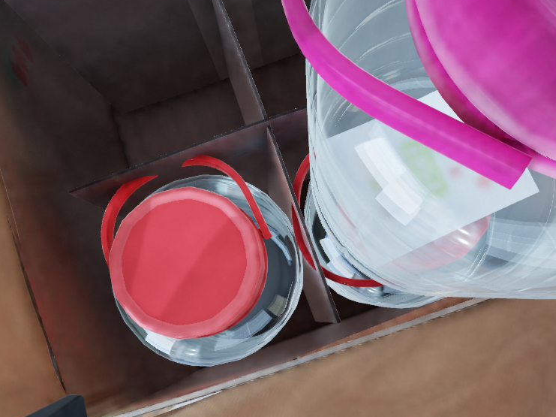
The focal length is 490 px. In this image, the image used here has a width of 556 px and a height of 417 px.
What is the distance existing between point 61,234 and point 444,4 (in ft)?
1.204

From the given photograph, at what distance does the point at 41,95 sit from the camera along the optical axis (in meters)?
0.494

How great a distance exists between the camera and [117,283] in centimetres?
34.4

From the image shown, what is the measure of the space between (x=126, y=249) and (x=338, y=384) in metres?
0.171

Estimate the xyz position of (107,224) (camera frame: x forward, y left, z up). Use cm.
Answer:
(39.8, 13.5, -1.3)

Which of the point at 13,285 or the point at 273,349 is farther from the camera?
the point at 273,349

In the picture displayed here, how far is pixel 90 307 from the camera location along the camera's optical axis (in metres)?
0.397

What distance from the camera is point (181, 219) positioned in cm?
35.1

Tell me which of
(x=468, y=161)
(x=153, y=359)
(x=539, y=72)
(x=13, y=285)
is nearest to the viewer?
(x=539, y=72)

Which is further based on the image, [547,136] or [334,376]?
[334,376]

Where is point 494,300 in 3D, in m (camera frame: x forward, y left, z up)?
(0.316, -0.142, -0.060)

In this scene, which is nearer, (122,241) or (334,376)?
(334,376)

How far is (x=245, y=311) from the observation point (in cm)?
36.5

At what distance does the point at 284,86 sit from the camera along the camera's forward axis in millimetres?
671

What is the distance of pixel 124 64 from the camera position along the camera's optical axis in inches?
21.65

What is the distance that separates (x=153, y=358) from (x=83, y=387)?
0.462 feet

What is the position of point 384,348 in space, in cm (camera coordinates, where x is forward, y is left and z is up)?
(30.9, -6.8, -8.9)

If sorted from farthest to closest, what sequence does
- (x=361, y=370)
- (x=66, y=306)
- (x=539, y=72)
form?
(x=66, y=306) > (x=361, y=370) > (x=539, y=72)

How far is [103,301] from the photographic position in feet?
1.389

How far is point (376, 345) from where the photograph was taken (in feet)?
1.022

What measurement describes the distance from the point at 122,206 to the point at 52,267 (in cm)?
10.6

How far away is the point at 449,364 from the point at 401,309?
0.624ft

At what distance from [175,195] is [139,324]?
9.1cm
